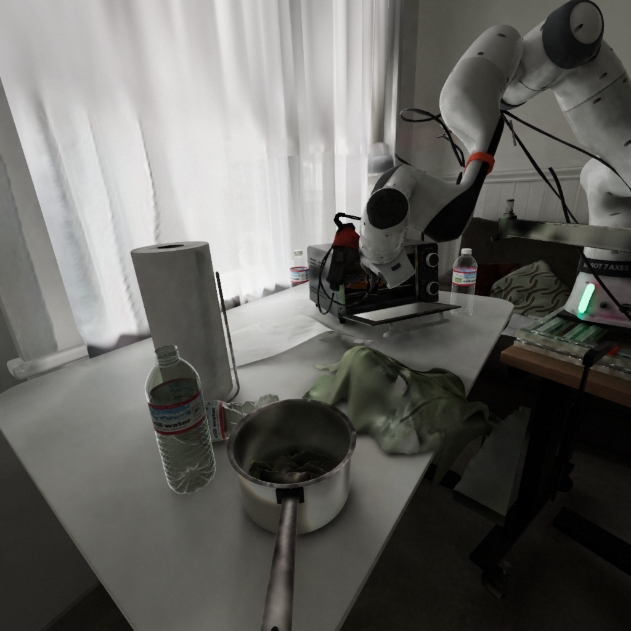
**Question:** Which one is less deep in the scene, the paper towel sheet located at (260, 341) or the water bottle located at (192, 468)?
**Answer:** the water bottle

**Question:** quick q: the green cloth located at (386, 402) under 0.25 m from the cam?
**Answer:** no

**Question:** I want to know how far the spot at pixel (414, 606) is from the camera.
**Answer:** 0.939 m

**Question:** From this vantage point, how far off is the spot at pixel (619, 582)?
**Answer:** 0.972 m

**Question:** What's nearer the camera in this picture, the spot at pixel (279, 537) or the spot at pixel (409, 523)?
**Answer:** the spot at pixel (279, 537)

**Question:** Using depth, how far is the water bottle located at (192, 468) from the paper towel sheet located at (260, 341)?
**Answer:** 0.454 m

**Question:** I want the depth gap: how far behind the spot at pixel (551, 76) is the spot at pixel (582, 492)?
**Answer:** 0.624 m

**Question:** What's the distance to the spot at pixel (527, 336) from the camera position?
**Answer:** 0.758 m

